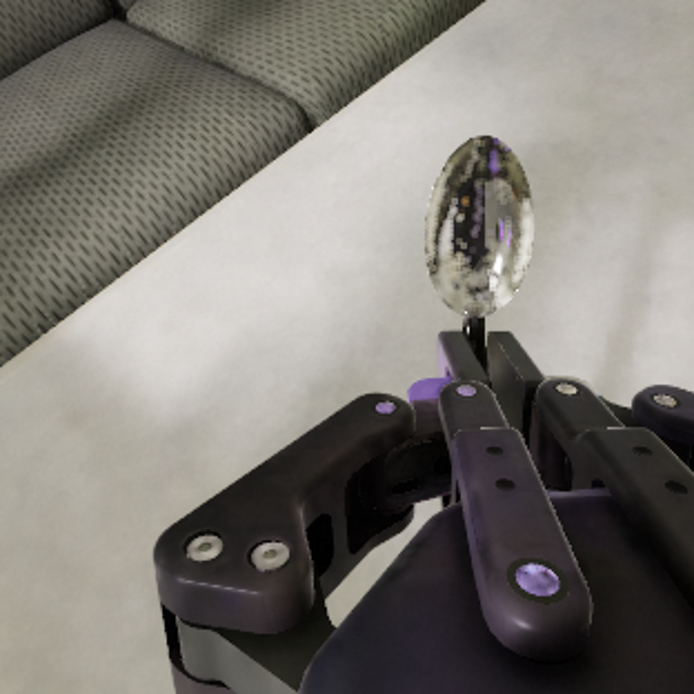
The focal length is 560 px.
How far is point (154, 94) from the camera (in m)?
0.713
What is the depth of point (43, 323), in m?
0.572
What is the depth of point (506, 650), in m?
0.066
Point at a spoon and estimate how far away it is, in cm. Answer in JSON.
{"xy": [483, 265], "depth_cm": 16.5}
